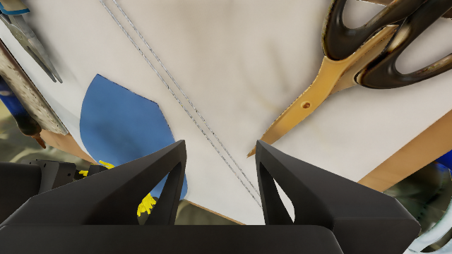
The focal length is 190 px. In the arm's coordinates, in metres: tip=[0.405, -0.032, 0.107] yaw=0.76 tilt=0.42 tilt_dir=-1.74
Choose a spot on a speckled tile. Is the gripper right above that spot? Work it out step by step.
Speckled tile: pixel (42, 110)
Where the gripper would land: (243, 101)
Gap right in the picture ≈ -0.306 m
Gap up in the picture ≈ -0.081 m
Picture right, in the arm's axes = (cos(yaw), sin(yaw)) = (cos(0.76), sin(0.76)) = (0.725, 0.689)
Picture up, in the arm's axes = (-sin(yaw), cos(yaw)) = (-0.689, 0.725)
Move = gap right * picture right + gap up * picture up = -0.306 * (0.725, 0.689) + (-0.081) * (-0.689, 0.725) = (-0.166, -0.270) m
New position = tip + move = (0.405, -0.032) + (-0.166, -0.270) = (0.239, -0.302) m
Length of the move = sqrt((-0.166)^2 + (-0.270)^2) = 0.317 m
Lined up (within 0.02 m)? 0.317 >= 0.02, so no
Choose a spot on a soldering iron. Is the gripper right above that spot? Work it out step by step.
Soldering iron: pixel (32, 125)
Where the gripper would land: (243, 101)
Gap right in the picture ≈ -0.347 m
Gap up in the picture ≈ -0.116 m
Picture right, in the arm's axes = (cos(yaw), sin(yaw)) = (cos(0.76), sin(0.76)) = (0.725, 0.689)
Picture up, in the arm's axes = (-sin(yaw), cos(yaw)) = (-0.689, 0.725)
Move = gap right * picture right + gap up * picture up = -0.347 * (0.725, 0.689) + (-0.116) * (-0.689, 0.725) = (-0.172, -0.323) m
New position = tip + move = (0.405, -0.032) + (-0.172, -0.323) = (0.233, -0.355) m
Length of the move = sqrt((-0.172)^2 + (-0.323)^2) = 0.366 m
Lined up (within 0.02 m)? 0.366 >= 0.02, so no
